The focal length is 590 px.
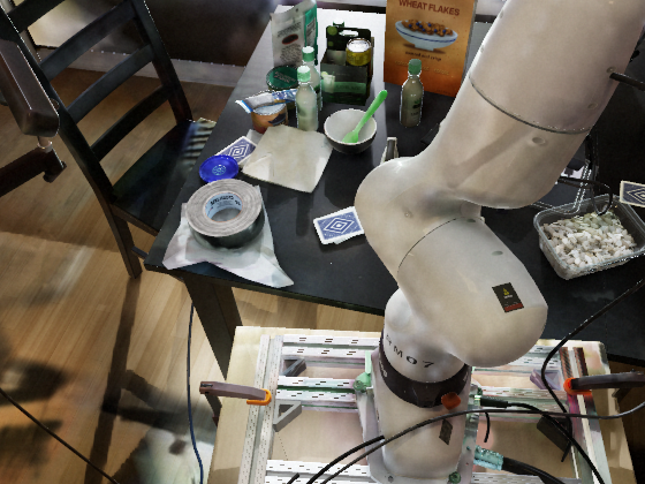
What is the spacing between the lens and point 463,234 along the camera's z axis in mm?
567

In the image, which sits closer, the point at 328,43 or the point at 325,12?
the point at 328,43

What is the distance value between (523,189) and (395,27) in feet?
3.170

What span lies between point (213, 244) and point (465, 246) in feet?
2.275

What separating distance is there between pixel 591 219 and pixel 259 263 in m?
0.640

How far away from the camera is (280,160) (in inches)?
51.44

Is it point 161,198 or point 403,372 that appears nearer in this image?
point 403,372

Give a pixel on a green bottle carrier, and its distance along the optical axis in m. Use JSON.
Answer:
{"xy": [340, 88], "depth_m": 1.397}

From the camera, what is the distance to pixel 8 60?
65.8 cm

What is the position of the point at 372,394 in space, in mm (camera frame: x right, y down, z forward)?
(71, 218, 839)

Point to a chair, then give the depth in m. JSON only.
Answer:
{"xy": [161, 188], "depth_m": 1.689}

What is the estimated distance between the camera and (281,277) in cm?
111.1

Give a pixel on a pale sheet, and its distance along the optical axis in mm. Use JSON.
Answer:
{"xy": [187, 252], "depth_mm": 1167}

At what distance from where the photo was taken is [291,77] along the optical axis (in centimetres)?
140.0

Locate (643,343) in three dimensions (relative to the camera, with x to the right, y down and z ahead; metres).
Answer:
(0.546, 0.174, 1.009)

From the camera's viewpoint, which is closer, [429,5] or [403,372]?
[403,372]

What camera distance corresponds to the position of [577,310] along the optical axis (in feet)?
3.461

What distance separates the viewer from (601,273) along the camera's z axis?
1101 millimetres

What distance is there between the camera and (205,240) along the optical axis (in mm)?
1153

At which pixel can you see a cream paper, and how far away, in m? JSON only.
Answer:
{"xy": [304, 163], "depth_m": 1.304}

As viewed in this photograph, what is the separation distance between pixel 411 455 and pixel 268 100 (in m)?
0.862
